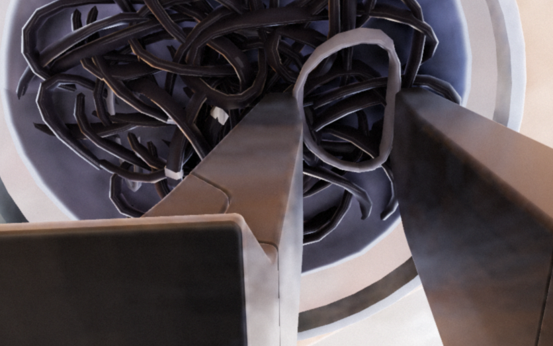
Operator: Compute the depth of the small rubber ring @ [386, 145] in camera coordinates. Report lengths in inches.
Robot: Approx. 4.5 in.
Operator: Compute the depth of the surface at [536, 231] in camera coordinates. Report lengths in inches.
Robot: Approx. 2.7 in.
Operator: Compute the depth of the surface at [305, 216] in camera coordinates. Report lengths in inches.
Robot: Approx. 4.9 in.
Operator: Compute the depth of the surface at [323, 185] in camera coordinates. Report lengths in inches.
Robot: Approx. 4.8 in.
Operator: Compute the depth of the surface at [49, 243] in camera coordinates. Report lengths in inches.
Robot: Approx. 1.6 in.
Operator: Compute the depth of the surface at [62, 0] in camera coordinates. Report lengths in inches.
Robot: Approx. 4.2 in.
